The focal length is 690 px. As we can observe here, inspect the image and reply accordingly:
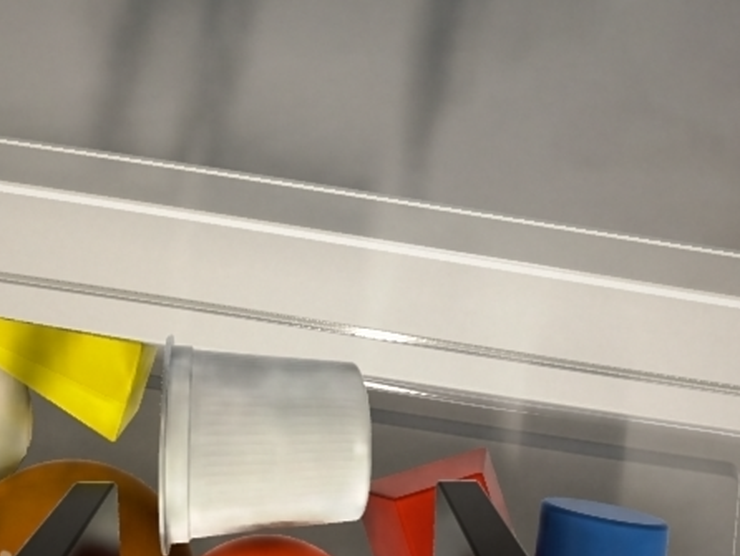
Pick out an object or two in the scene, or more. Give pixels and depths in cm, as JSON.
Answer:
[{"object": "silvery white container", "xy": [297, 427], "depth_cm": 14.5}, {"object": "yellow wedge block", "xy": [62, 365], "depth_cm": 15.5}]

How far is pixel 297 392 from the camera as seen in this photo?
0.489ft

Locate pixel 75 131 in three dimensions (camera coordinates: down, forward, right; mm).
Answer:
(-42, 196, -86)

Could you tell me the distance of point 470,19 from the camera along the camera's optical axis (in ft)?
0.688

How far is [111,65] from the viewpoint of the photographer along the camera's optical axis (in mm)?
199

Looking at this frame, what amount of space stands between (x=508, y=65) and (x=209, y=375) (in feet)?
0.417

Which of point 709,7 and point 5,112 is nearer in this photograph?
point 5,112

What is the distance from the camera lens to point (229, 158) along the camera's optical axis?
0.651ft

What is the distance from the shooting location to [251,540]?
0.503ft

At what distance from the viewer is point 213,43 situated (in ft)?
0.664

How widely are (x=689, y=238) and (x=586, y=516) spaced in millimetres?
89

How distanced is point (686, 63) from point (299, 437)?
6.20 inches

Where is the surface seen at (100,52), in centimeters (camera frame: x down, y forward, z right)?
(-6.6, 19.9, -8.0)

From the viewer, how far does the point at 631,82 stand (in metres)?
0.211

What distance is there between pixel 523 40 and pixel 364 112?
0.051m

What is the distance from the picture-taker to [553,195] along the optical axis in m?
0.205
